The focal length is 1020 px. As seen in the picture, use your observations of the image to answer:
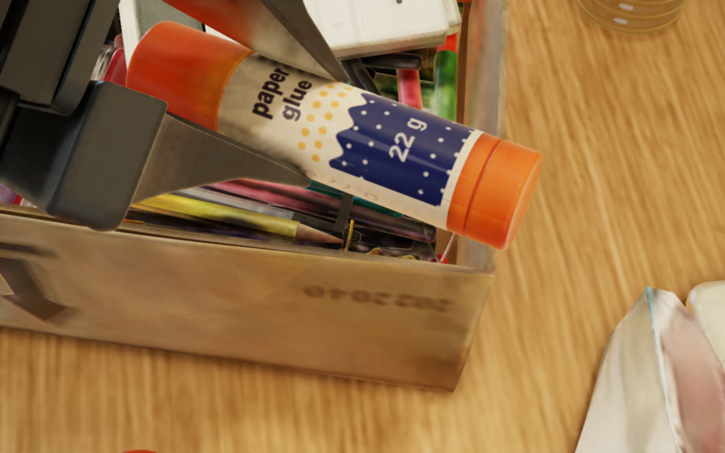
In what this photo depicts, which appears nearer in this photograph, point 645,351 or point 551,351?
point 645,351

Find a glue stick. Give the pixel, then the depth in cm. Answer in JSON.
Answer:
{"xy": [439, 169], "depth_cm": 23.5}

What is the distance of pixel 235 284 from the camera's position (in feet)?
1.138

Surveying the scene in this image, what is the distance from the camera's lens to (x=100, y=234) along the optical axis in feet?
1.073

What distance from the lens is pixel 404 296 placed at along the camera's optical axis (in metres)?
0.341

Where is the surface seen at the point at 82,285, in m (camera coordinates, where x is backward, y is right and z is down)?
(-0.365, -0.101, 0.021)

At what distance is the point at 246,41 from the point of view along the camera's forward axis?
9.75 inches

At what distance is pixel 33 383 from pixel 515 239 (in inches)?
8.32

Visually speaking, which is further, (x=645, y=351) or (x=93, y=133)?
(x=645, y=351)

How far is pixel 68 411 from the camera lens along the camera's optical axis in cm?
40.1

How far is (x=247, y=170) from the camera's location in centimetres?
22.1

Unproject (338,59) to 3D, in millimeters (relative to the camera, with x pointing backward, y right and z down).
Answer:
(-414, -10, -68)

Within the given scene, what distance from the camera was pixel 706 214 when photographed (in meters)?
0.460

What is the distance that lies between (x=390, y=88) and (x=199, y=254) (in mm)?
143

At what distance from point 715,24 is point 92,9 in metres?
0.440

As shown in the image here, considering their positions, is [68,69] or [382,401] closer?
[68,69]

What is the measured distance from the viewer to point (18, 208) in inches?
12.70

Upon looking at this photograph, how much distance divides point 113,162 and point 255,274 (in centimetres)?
19.6
